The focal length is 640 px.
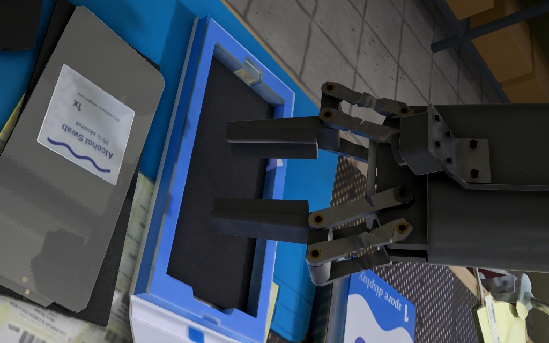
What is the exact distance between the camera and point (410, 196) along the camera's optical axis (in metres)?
0.340

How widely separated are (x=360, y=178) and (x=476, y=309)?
25.2 centimetres

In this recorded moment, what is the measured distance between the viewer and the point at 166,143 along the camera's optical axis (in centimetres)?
40.8

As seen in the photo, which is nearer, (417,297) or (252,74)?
(252,74)

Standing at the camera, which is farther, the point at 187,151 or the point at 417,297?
the point at 417,297

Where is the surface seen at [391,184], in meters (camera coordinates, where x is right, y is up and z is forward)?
(0.064, -0.007, 0.352)

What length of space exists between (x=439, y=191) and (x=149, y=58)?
202mm

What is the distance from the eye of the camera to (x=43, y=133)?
0.332 metres

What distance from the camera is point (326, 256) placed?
33.1cm

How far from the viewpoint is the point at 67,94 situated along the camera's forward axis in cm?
35.0

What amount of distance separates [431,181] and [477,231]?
3.5 cm

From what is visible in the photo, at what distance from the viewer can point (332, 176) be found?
56.5 cm

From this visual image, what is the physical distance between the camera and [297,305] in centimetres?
48.3

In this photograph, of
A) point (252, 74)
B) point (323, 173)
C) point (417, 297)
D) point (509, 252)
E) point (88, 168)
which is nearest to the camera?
point (509, 252)

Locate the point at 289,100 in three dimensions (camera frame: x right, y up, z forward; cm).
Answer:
(1.2, 5.6, 51.0)

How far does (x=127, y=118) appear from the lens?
1.250ft

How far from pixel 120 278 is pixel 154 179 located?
68 millimetres

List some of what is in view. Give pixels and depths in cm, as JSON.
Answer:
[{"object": "white alcohol swab packet", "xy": [90, 142], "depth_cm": 35.4}, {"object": "glossy grey rectangular sheet", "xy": [74, 240], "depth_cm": 33.3}]
